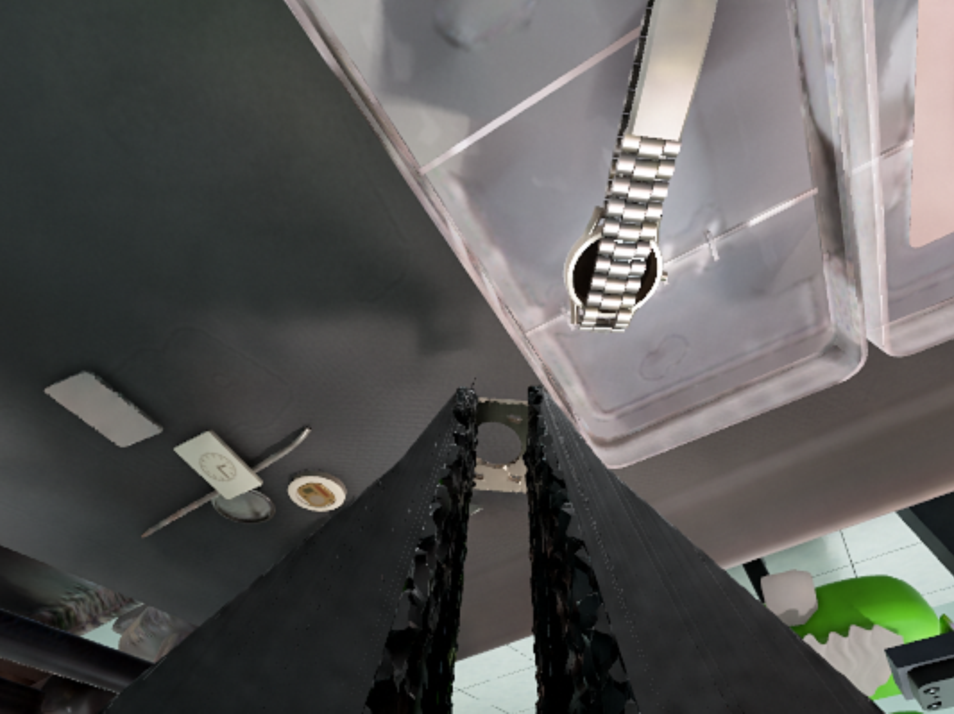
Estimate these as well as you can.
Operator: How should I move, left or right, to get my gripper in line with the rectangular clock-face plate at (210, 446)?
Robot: left
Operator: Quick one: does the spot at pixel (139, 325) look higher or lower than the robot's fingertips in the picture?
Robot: higher
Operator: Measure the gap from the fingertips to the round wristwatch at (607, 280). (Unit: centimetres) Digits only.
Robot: 4.7
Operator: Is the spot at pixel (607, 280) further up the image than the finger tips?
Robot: yes
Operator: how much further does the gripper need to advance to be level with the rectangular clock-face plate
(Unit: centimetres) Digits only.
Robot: 3.3
